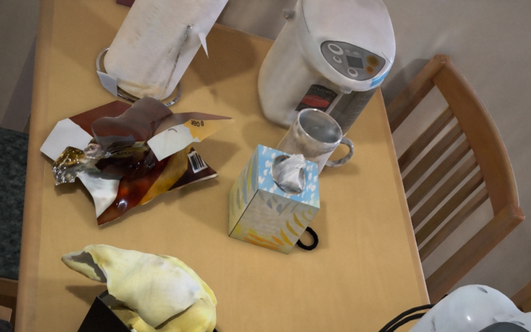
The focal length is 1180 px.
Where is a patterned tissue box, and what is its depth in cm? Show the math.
Position in the image: (268, 185)
Endpoints: (260, 246), (288, 153)
Apparent size = sqrt((288 - 260)^2 + (246 - 153)^2) = 97 px
Physical size: about 17.0 cm
Distance from the camera = focal length * physical size / apparent size = 1180 * 17.0 / 97 = 206.8 cm
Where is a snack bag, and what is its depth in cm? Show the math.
Position in the image: (154, 126)
Endpoints: (125, 111), (152, 167)
Apparent size = sqrt((152 - 125)^2 + (167 - 111)^2) = 62 px
Physical size: about 10.6 cm
Distance from the camera = focal length * physical size / apparent size = 1180 * 10.6 / 62 = 201.7 cm
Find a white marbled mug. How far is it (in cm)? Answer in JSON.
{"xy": [302, 137], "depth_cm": 218.2}
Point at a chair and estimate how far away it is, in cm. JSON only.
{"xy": [505, 199], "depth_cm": 233.5}
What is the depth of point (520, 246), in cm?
313.5
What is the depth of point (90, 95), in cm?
215.3
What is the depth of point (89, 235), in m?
1.921
